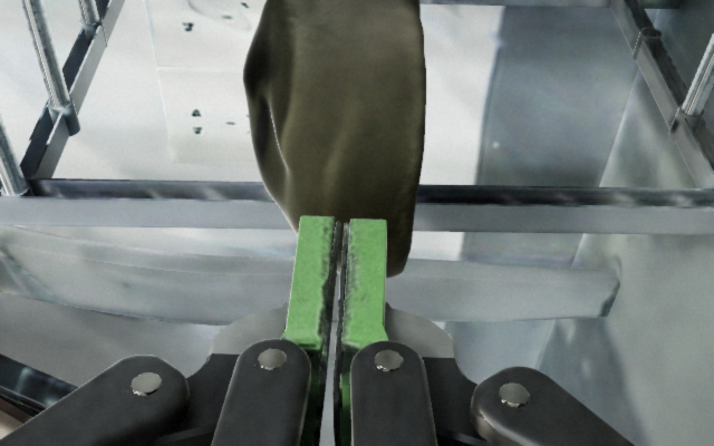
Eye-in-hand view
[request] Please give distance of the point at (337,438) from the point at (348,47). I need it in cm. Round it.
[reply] approx 10 cm
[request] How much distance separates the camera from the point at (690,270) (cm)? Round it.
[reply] Looks like 47 cm.
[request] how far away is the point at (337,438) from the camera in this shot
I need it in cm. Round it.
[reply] About 12 cm.
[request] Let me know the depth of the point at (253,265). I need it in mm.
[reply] The camera is 533 mm from the point at (253,265).
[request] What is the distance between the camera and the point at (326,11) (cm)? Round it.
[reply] It's about 19 cm away.
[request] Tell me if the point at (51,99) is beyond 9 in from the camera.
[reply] yep
